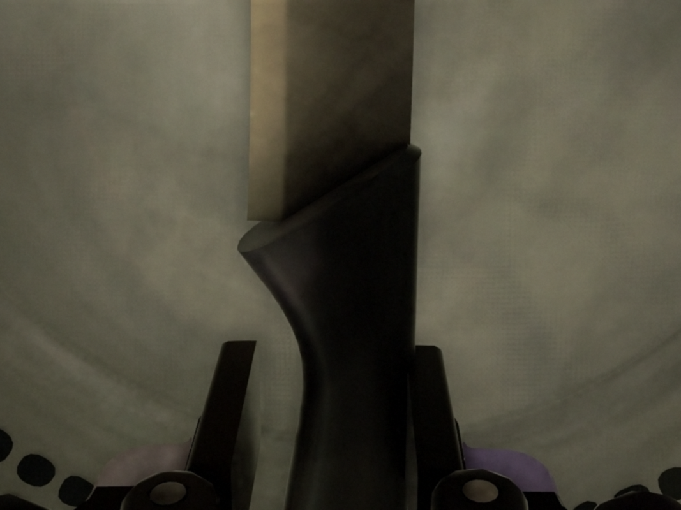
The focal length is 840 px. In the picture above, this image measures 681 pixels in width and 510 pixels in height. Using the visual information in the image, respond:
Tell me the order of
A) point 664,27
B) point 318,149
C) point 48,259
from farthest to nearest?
point 48,259 > point 664,27 > point 318,149

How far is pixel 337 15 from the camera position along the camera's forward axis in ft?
0.398

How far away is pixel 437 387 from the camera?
13.1 centimetres

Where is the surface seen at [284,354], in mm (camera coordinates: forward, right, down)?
(190, -13, 23)

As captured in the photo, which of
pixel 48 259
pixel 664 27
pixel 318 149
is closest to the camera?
pixel 318 149

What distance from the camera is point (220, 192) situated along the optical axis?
0.174 meters

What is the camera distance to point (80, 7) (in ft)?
0.521

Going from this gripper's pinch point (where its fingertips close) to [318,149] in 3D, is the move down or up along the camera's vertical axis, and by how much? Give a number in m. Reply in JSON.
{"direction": "up", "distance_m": 0.041}

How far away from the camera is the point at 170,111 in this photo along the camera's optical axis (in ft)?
0.548

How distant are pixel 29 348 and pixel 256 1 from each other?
101 millimetres

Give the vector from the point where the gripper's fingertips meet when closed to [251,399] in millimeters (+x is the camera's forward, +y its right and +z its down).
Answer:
(-13, -13, -1)

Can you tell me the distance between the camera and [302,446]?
14.3cm

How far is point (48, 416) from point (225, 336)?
0.140ft

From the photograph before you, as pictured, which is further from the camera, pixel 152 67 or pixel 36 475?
pixel 36 475

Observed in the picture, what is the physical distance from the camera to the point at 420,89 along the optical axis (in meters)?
0.165

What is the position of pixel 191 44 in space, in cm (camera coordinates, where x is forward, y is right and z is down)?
(16.1, -2.9, -4.0)

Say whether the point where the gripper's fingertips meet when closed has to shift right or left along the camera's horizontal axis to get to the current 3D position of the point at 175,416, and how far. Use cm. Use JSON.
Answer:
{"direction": "left", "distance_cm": 3.6}

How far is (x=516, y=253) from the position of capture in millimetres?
179

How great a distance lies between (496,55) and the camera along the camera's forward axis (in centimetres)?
16.1

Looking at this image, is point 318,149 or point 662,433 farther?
point 662,433

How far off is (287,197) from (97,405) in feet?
0.280

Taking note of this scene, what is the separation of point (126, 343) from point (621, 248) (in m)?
0.110

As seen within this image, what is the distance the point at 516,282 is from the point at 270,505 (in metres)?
0.077

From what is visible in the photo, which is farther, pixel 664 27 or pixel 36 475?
pixel 36 475

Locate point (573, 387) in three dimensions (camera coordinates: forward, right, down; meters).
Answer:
(0.190, 0.053, 0.030)

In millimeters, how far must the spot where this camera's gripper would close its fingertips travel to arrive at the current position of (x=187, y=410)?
55

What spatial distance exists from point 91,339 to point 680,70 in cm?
13.5
